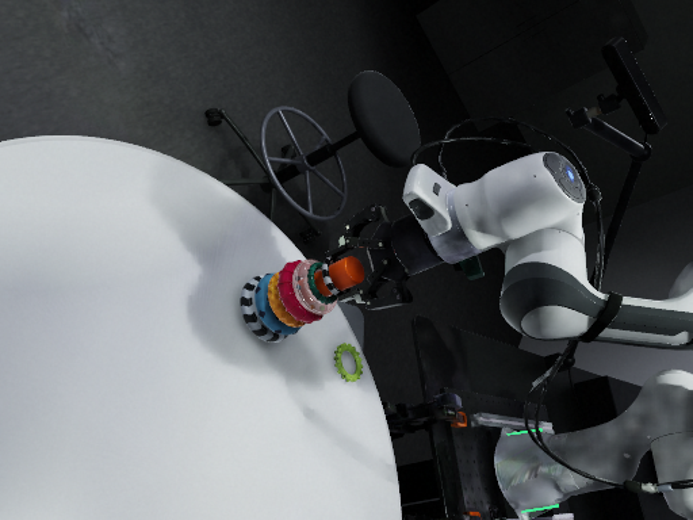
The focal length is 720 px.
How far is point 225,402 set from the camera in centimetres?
98.7

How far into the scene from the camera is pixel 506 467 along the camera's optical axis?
1368 millimetres

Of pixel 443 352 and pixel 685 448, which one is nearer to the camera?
pixel 685 448

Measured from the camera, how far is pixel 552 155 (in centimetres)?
82.6

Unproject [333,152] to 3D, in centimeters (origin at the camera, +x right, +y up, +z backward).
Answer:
(-4.7, 39.6, -264.2)

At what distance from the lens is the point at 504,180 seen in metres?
0.83

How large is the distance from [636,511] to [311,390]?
1.08 metres

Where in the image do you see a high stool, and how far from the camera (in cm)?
(371, 110), 237.6 cm

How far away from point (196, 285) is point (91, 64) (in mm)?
1733

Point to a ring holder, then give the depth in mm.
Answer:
[257,327], 1056 mm

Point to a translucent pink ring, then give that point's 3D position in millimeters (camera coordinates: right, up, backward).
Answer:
(301, 293), at (-64, -47, -1008)

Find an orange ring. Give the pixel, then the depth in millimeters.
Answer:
(286,318), 1036 millimeters

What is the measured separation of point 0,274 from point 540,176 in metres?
0.61

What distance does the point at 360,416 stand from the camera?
1.21 m

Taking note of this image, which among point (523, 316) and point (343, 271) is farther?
point (343, 271)

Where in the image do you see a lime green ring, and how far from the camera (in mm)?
[353, 375], 1212 mm

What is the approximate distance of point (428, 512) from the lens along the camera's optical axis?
2397mm

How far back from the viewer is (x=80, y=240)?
89.5 cm

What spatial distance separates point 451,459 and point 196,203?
679mm

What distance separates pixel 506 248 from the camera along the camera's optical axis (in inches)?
35.38

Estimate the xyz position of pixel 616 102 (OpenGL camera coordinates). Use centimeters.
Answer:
(46.1, 26.9, -122.6)

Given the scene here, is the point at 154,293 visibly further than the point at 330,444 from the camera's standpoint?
No
